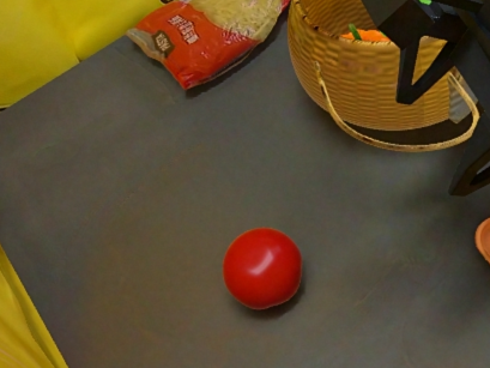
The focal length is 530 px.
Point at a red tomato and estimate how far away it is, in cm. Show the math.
Pixel: (254, 255)
Edge pixels: (262, 227), (262, 308)
Apparent size = 308 - 227 = 81 px
Physical size ≈ 7.0 cm
Depth = focal length · physical size / apparent size = 530 · 7.0 / 81 = 45.8 cm
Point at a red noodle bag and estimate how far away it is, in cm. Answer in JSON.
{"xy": [217, 44], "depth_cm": 69.6}
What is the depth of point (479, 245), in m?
0.481
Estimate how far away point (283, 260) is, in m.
0.458
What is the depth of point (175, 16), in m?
0.744
